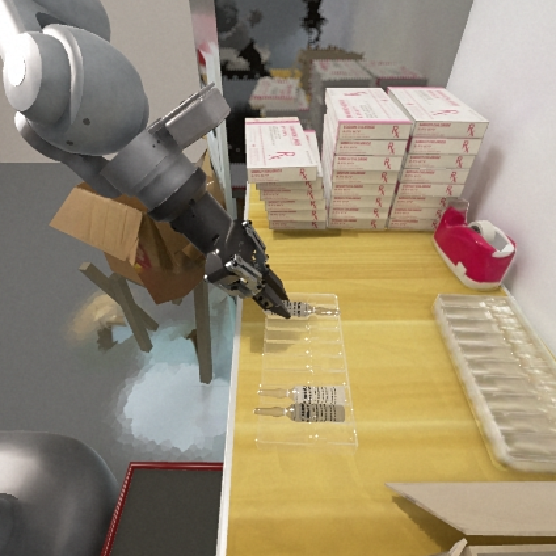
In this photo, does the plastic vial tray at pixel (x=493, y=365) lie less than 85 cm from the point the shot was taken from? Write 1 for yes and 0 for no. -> 1
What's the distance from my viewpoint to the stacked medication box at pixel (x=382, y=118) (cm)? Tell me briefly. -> I'd say 49 cm.
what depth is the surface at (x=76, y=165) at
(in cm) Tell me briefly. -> The surface at (x=76, y=165) sits about 29 cm away.
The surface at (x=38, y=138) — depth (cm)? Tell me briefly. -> 26 cm, roughly.
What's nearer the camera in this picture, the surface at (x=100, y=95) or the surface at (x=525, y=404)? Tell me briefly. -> The surface at (x=100, y=95) is closest.
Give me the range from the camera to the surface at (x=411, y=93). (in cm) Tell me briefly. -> I'd estimate 59 cm.
